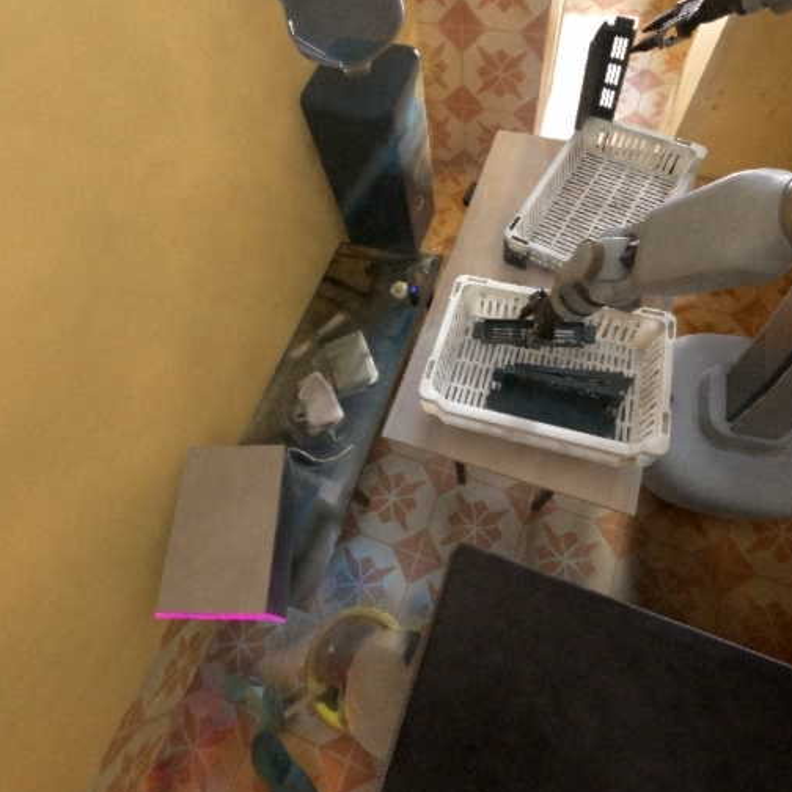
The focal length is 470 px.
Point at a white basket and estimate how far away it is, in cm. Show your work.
Location: (649, 326)
Edges: (435, 346), (670, 389)
Span in the image = sqrt((670 - 435)^2 + (389 - 346)^2) = 239 px
Physical span ≈ 41.4 cm
Distance from the camera = focal length * physical span / span in the image = 470 * 41.4 / 239 = 81.4 cm
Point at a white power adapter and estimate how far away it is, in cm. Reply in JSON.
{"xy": [310, 404], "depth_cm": 134.6}
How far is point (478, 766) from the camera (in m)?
0.79
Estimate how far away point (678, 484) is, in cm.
135.3
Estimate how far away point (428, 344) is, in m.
1.05
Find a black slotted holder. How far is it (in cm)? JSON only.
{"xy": [601, 63], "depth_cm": 102.1}
